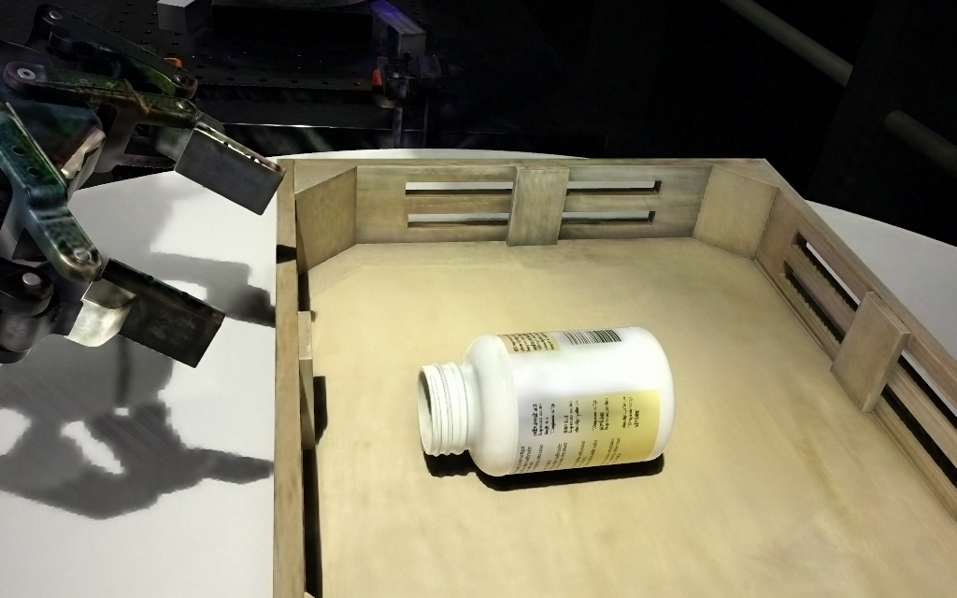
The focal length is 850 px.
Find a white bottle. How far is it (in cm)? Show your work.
Location: (491, 407)
Endpoints: (417, 413), (674, 387)
Size in pixels = √((674 - 417)² + (413 - 387)²) = 258 px
Real size ≈ 10.4 cm
Depth = focal length × real size / size in pixels = 850 × 10.4 / 258 = 34.3 cm
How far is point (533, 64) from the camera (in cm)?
84.2
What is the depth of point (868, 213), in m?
1.296
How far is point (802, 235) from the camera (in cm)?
45.0
